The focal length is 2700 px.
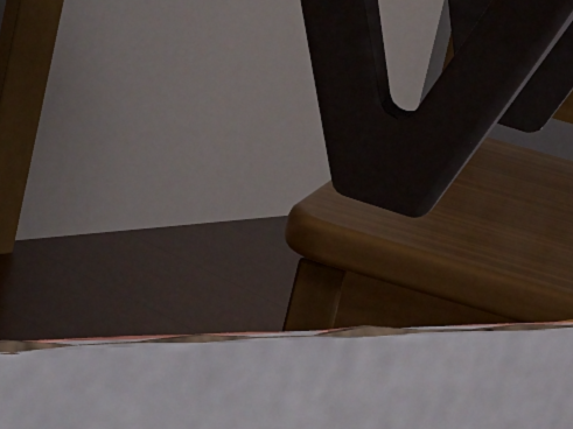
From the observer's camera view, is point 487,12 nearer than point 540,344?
No

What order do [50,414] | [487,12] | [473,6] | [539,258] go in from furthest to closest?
[539,258] > [473,6] > [487,12] > [50,414]

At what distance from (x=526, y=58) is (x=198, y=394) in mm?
150

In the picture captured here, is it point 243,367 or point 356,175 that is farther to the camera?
point 356,175

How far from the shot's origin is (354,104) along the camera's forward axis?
38.9 centimetres

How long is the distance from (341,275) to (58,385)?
1.70 meters

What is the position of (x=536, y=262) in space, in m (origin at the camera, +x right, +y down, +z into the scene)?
(0.178, 0.035, 1.925)

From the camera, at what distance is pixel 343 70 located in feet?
1.27

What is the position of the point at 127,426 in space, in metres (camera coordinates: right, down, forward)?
(-0.014, 0.018, 0.234)

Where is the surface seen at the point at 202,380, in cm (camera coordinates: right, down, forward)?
(-0.7, 1.5, 23.8)

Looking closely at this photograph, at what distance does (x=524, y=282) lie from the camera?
187.0cm

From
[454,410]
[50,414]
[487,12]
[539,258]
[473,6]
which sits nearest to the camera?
[50,414]

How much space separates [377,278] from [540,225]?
191mm

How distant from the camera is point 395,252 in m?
1.89

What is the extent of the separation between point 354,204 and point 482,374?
170.9 centimetres

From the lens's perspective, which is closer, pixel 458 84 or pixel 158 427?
pixel 158 427

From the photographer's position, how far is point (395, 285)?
6.218ft

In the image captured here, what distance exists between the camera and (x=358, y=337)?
0.813 ft

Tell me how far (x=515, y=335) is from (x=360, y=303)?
1673 mm

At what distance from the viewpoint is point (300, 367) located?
0.24 metres

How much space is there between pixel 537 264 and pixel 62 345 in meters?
1.71

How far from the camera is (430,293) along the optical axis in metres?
1.89

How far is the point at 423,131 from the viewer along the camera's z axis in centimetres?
38.7
